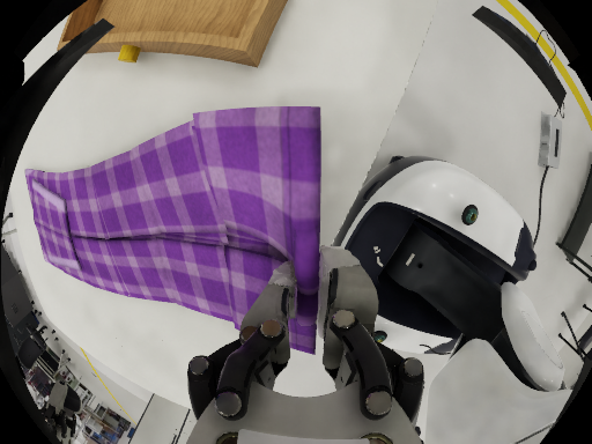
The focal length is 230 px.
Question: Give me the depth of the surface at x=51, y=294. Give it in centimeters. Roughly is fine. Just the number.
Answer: 27

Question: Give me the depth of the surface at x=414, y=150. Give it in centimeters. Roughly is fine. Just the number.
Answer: 72

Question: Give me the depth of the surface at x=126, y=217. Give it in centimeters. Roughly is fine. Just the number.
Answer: 18

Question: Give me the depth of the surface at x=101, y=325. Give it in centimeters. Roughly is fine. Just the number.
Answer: 28

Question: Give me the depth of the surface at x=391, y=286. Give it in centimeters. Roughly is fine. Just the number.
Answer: 69

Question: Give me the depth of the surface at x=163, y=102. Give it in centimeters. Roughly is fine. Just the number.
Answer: 15

